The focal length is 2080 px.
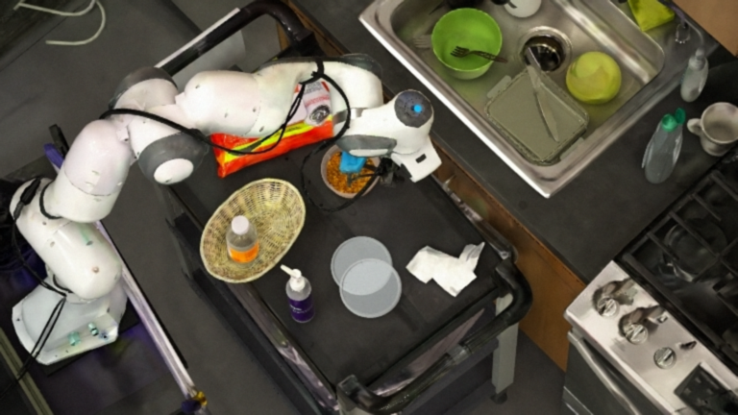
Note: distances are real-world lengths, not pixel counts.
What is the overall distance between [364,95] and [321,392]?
798 millimetres

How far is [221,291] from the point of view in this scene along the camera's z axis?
4.382 meters

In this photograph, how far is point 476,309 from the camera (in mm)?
4000

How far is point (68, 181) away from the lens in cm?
355.2

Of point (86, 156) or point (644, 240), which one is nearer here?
point (86, 156)

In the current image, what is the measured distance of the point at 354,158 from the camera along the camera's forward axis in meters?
3.805

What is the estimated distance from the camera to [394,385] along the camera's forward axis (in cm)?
423.6

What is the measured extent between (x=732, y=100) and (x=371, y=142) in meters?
0.829

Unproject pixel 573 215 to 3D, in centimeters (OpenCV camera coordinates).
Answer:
(39.5, 1.6, 402.0)

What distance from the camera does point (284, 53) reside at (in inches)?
165.31

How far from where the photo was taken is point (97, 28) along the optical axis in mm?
5172

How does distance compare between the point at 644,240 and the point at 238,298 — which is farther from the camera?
the point at 238,298

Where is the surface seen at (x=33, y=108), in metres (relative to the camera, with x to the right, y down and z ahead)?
(-0.823, -0.244, 5.097)

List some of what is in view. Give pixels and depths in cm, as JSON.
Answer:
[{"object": "green dish", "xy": [470, 22], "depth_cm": 427.6}, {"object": "beige woven basket", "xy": [293, 231], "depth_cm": 402.5}, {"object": "white crumpled napkin", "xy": [453, 271], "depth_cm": 399.7}, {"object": "plastic lid", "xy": [359, 293], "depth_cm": 400.1}, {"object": "lunch box", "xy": [515, 107], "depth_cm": 424.5}, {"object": "clear dish soap bottle", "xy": [666, 151], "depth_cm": 389.6}]

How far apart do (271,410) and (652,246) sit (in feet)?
3.985

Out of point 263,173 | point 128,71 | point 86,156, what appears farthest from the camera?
point 128,71

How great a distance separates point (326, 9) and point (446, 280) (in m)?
0.624

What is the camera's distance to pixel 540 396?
478.4 centimetres
